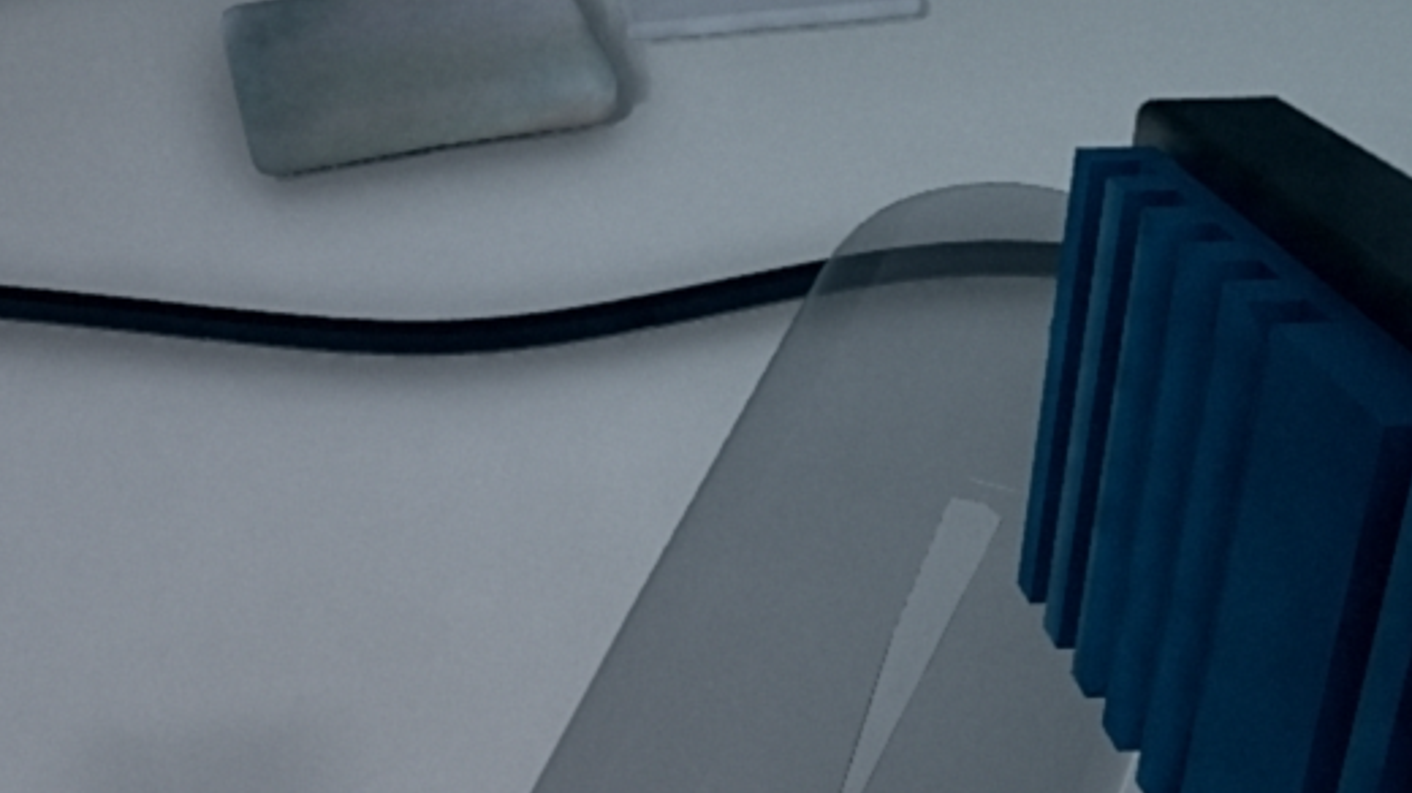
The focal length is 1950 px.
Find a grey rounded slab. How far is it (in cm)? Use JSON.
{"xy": [313, 88], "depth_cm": 33.3}
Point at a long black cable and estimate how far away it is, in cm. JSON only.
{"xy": [446, 343], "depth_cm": 31.1}
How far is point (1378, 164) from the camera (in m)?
0.071
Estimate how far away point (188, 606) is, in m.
0.288
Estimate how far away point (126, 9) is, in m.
0.366
